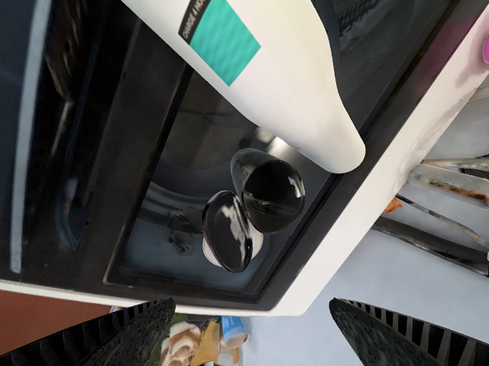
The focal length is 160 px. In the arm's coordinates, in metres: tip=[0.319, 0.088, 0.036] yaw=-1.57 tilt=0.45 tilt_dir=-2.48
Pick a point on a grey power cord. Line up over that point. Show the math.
Grey power cord: pixel (473, 235)
Spot straight below the gripper: (239, 241)
Offset right in the picture: about 0.361 m
Offset up in the picture: about -0.082 m, after correcting for the viewing angle (in raw pixels, the point is above the landing spot)
Picture right, in the arm's axes = (cos(yaw), sin(yaw)) = (cos(-1.57), sin(-1.57)) = (0.001, -1.000)
Picture up, in the arm's axes = (-sin(yaw), cos(yaw)) = (1.000, 0.001)
Move = offset right * picture right + offset up * picture up = 0.361 * (0.001, -1.000) + (-0.082) * (1.000, 0.001) = (-0.082, -0.361) m
Goal = tip + move = (0.319, 0.088) + (-0.082, -0.361) = (0.237, -0.273) m
Length of the move = sqrt((-0.082)^2 + (-0.361)^2) = 0.370 m
Lined up before moving (within 0.02 m)? 0.370 >= 0.02, so no
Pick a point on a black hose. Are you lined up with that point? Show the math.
Black hose: pixel (429, 242)
Spot straight below the gripper: (239, 241)
Offset right in the picture: about 0.397 m
Offset up in the picture: about -0.146 m
Picture right, in the arm's axes = (cos(yaw), sin(yaw)) = (cos(-1.57), sin(-1.57)) = (0.001, -1.000)
Picture up, in the arm's axes = (-sin(yaw), cos(yaw)) = (1.000, 0.001)
Move = offset right * picture right + offset up * picture up = 0.397 * (0.001, -1.000) + (-0.146) * (1.000, 0.001) = (-0.146, -0.397) m
Goal = tip + move = (0.319, 0.088) + (-0.146, -0.397) = (0.173, -0.309) m
Length of the move = sqrt((-0.146)^2 + (-0.397)^2) = 0.423 m
Lined up (within 0.02 m)? 0.423 >= 0.02, so no
